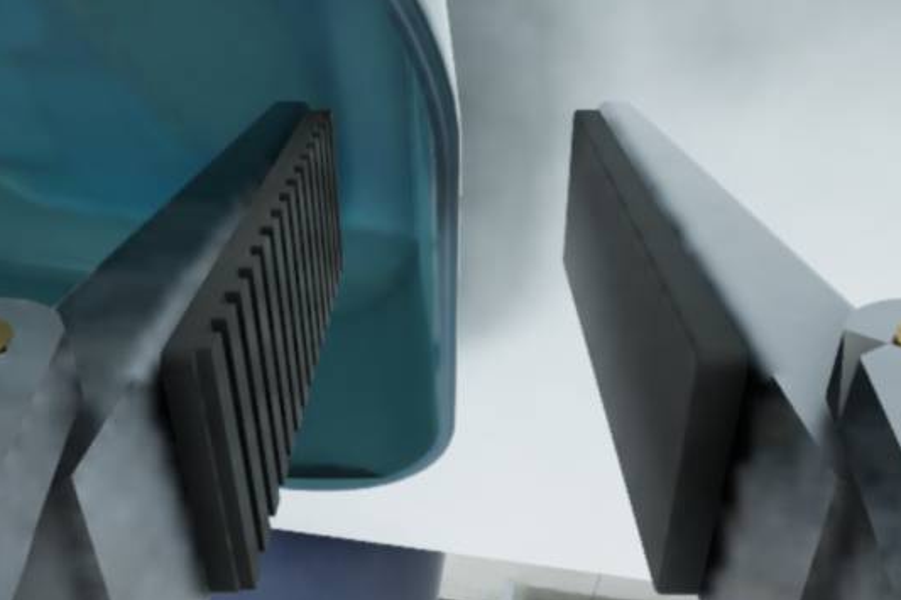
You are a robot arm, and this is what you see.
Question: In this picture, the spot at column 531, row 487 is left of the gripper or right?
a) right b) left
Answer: a) right

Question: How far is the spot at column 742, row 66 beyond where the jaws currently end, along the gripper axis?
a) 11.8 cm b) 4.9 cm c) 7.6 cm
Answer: b) 4.9 cm

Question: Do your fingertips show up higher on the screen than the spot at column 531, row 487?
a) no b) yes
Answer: b) yes

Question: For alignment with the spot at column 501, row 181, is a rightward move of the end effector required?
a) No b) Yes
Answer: b) Yes

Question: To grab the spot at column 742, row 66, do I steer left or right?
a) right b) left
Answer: a) right

